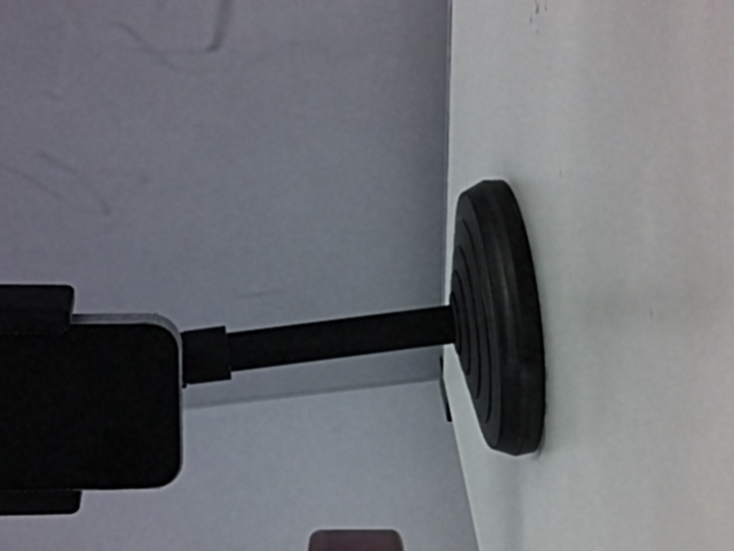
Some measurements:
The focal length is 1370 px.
(1) Tell me which of point (661, 264) and point (539, 40) is more distant from the lens.
Solution: Point (539, 40).
(2) Find the depth of point (553, 337). Use m.
Solution: 0.494 m.
(3) Check the photo: how much farther is point (81, 475) than point (622, 178) (m)?
Solution: 0.150 m.
(4) the depth at point (126, 380) (m)?
Solution: 0.511 m.
(5) Quick check: how far is point (126, 380) from point (12, 453) (m)?
Solution: 0.052 m.
(6) Determine the distance from point (539, 40) to point (81, 475). Use m.
Solution: 0.236 m.
(7) Depth of point (12, 453) from the viewer (m)?
Solution: 0.517 m.
(8) Q: distance between point (661, 264) and point (553, 337) (m)?
Solution: 0.151 m.
